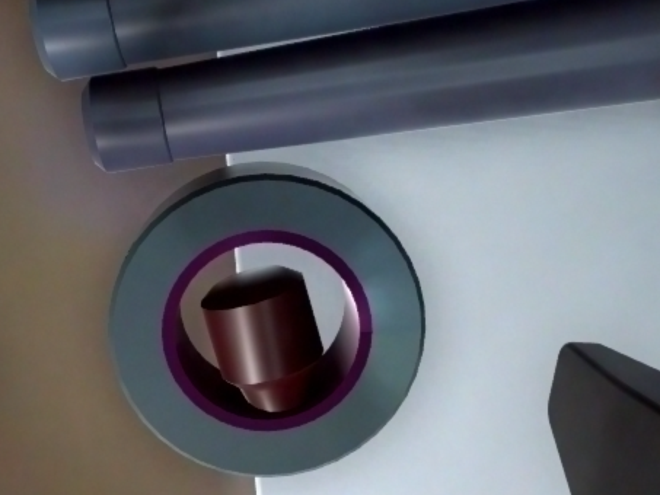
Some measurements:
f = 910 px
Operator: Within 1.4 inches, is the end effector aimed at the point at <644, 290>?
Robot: no
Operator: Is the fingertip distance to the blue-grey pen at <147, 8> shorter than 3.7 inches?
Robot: yes
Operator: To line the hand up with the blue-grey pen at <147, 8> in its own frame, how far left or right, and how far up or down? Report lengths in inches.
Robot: left 0.6 and up 1.5
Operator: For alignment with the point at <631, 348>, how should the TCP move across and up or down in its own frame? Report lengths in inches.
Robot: right 2.3 and down 0.5
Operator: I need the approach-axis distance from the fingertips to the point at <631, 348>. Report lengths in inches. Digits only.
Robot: 1.2
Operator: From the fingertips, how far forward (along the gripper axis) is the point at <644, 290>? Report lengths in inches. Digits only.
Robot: 1.3
